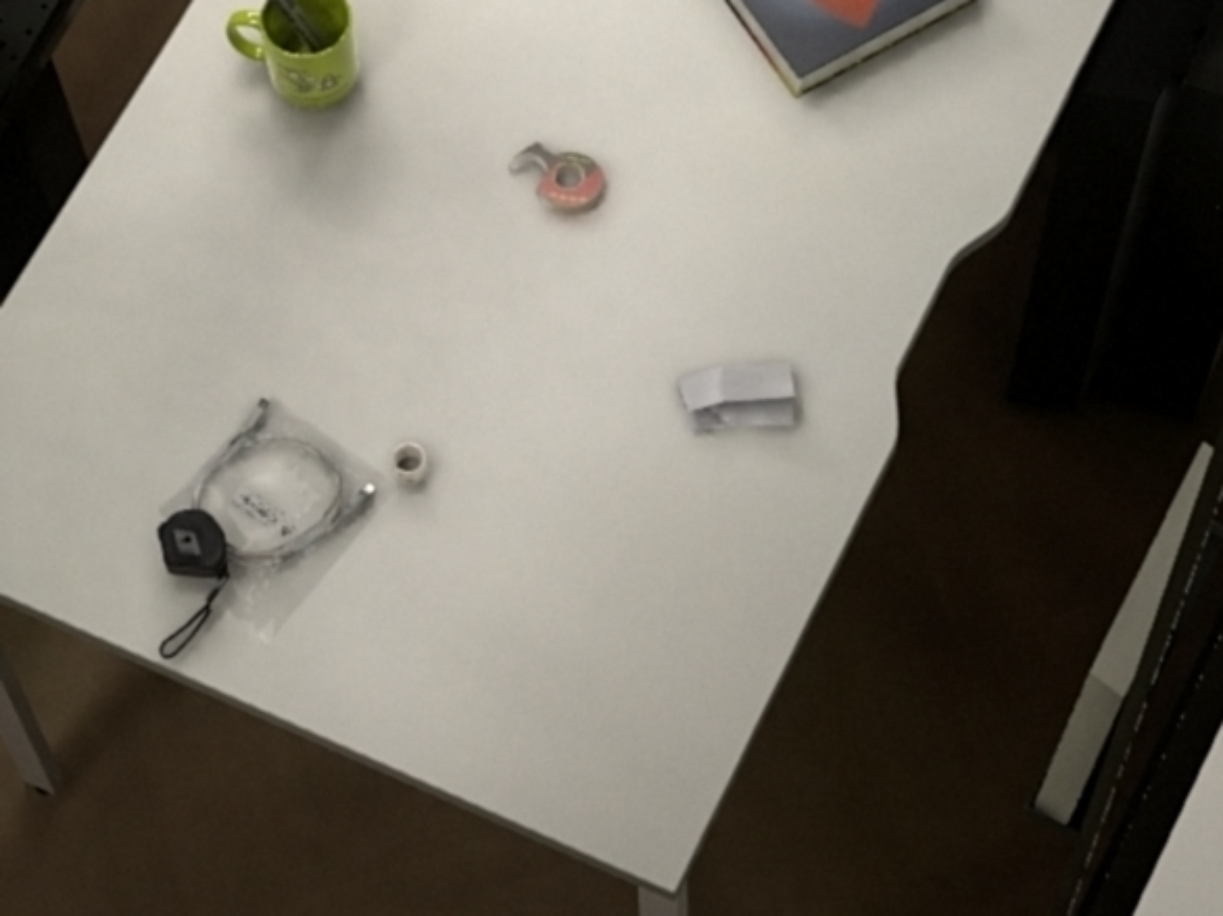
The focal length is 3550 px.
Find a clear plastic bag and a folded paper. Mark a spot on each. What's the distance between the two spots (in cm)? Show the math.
Clear plastic bag: pixel (320, 495), depth ≈ 312.0 cm
Folded paper: pixel (748, 389), depth ≈ 317.5 cm
Offset across the image ≈ 38.5 cm
Depth offset = 317.5 - 312.0 = 5.5 cm
Straight-line distance = √(offset across the image² + depth offset²) = √(38.5² + 5.5²) = 38.9 cm
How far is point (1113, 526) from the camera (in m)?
3.939
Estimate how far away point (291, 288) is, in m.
3.234
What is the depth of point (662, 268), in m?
3.255
